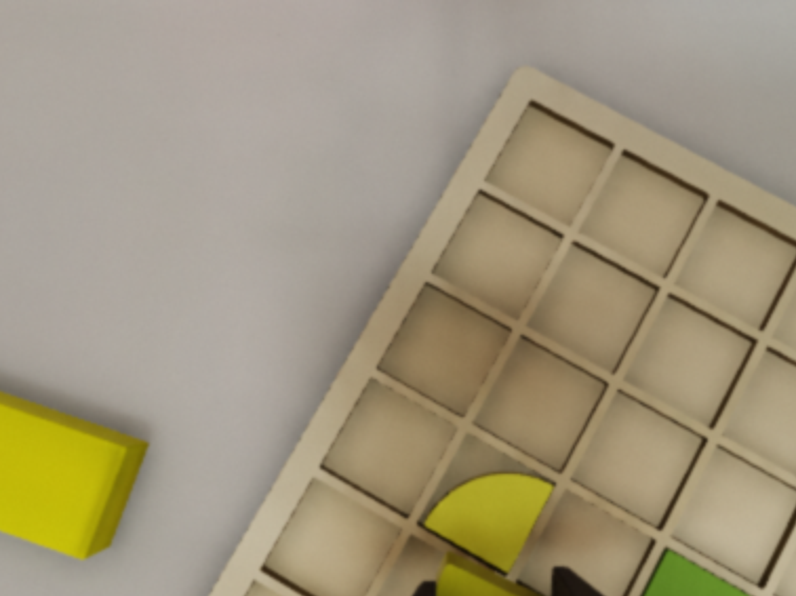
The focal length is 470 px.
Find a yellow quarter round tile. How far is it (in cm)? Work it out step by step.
Location: (502, 531)
Edge pixels: (465, 548), (508, 472)
Size in pixels = √((508 - 465)² + (548 - 472)²) = 87 px
True size ≈ 2.2 cm
Distance = focal length · true size / size in pixels = 470 · 2.2 / 87 = 11.9 cm
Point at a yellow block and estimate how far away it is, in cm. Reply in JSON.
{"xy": [51, 493], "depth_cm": 11.8}
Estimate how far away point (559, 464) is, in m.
0.125
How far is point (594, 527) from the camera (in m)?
0.123
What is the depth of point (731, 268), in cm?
12.9
